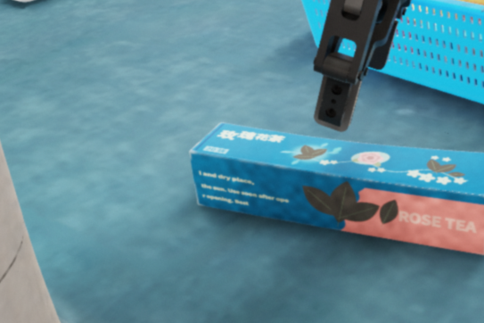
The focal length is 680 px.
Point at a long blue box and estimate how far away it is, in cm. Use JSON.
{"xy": [320, 193], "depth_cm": 47.1}
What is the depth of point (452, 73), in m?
0.629
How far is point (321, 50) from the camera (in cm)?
36.3
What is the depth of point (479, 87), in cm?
61.5
